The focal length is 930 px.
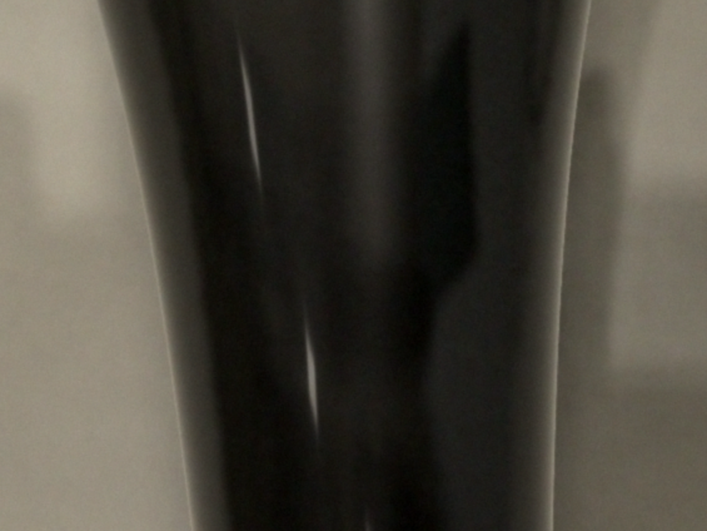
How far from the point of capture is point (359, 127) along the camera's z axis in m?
0.090

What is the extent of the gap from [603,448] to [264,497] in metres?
0.068

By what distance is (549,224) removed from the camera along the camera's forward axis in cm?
10.4

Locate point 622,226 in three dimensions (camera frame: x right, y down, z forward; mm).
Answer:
(43, -6, 148)

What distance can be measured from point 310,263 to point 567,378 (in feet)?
0.225

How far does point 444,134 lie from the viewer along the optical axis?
9.2 cm

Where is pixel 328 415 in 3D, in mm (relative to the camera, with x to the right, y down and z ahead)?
(-3, 15, 96)

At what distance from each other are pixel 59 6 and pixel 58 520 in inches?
3.26

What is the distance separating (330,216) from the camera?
0.092m

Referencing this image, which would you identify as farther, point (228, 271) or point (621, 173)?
point (621, 173)

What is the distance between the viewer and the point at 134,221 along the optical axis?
0.149 metres

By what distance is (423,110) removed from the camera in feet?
0.297

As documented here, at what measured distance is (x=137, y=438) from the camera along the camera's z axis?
148mm

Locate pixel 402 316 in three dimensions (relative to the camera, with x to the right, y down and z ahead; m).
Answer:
(0.005, 0.005, 0.094)

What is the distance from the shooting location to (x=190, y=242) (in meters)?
0.100

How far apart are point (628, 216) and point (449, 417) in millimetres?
66

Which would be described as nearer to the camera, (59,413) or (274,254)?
(274,254)

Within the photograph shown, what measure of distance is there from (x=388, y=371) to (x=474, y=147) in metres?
0.024

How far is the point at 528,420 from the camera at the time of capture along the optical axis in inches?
4.10

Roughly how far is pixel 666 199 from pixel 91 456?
10.0cm

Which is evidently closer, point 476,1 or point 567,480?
point 476,1
